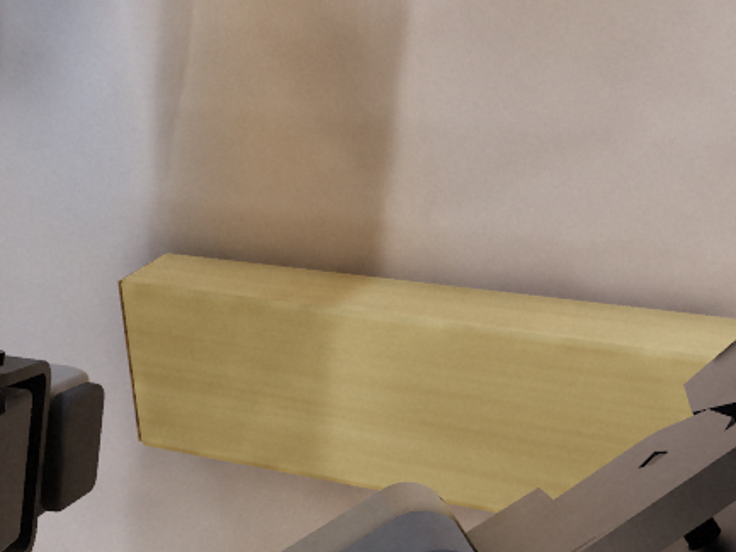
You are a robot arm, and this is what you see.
Prompt: How far does the camera sit from the spot at (111, 43)?
Response: 12.4 inches

Prompt: Say which is nearer to the lens: the spot at (639, 194) or the spot at (218, 439).
Response: The spot at (639, 194)

Prompt: Give me the depth of the spot at (444, 270).
Response: 11.6 inches

Prompt: The spot at (111, 43) and the spot at (444, 270): distance?
Response: 4.0 inches

Prompt: How far is the spot at (218, 439) to the spot at (189, 447)?
Response: 0.4 inches

